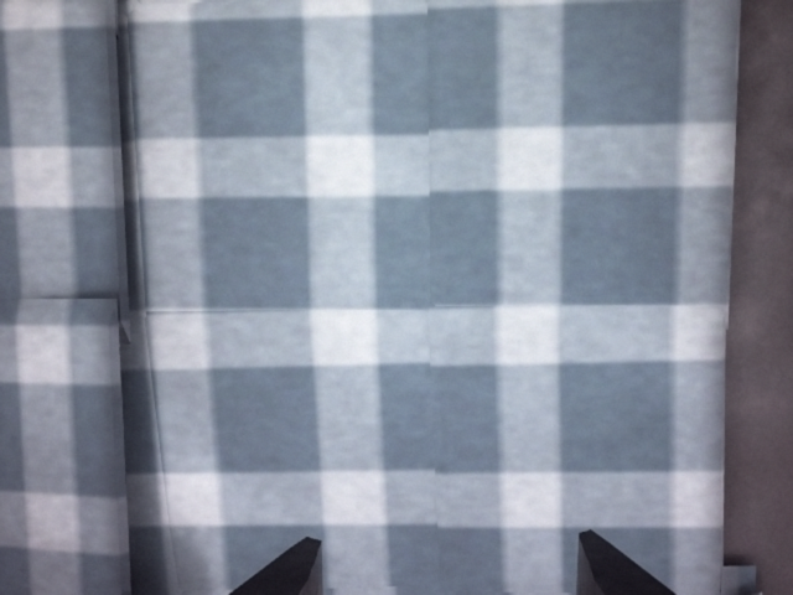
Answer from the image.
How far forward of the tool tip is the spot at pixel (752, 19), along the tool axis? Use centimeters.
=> Something like 8.5 cm.
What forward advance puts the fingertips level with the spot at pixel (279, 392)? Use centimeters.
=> Close to 7.6 cm.
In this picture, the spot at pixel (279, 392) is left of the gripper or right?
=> My answer: left.
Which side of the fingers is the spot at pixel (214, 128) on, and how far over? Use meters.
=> My estimate is 0.054 m left.
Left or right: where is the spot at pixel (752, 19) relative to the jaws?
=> Going by the photo, right.
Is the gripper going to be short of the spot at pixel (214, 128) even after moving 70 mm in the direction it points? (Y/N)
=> Y
